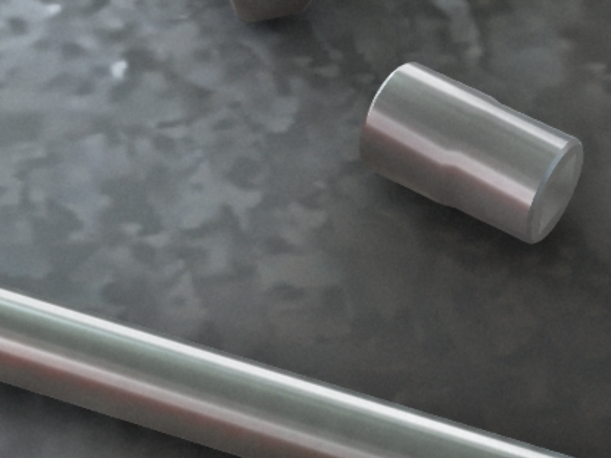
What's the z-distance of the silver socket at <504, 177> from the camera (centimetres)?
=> approximately 40.1cm
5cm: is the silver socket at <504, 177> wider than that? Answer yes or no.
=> no
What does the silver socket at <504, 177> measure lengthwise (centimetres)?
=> approximately 4.3cm
